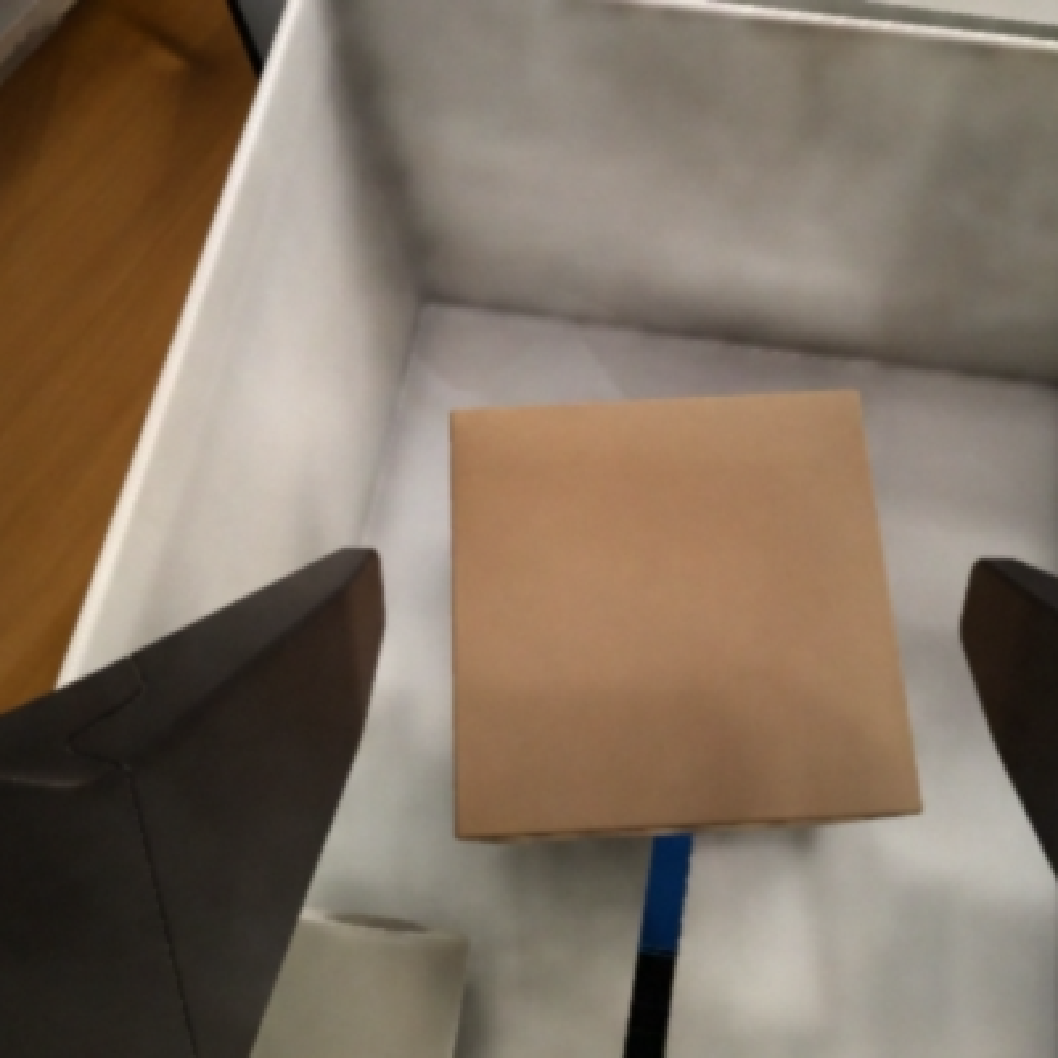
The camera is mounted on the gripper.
Tell me the width of the brown cube in the real world.
A: 0.218 m B: 0.113 m C: 0.058 m
C
Let me know the depth of the brown cube.
A: 0.066 m B: 0.132 m C: 0.033 m
B
